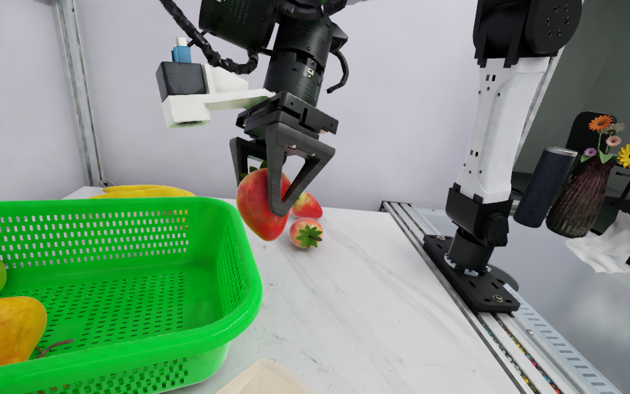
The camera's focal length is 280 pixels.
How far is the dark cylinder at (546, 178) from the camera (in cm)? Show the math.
Real size ≈ 21.3 cm
Edge pixels: (523, 225), (562, 147)
Size in pixels = √((562 - 523)² + (225 - 147)²) = 87 px
Depth = focal length · real size / size in pixels = 280 · 21.3 / 87 = 68.6 cm
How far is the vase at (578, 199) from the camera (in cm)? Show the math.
Real size ≈ 20.4 cm
Edge pixels: (563, 236), (597, 158)
Size in pixels = √((597 - 563)² + (236 - 158)²) = 85 px
Depth = focal length · real size / size in pixels = 280 · 20.4 / 85 = 67.2 cm
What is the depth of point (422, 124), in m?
0.725
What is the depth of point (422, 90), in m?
0.691
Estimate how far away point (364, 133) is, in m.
0.720
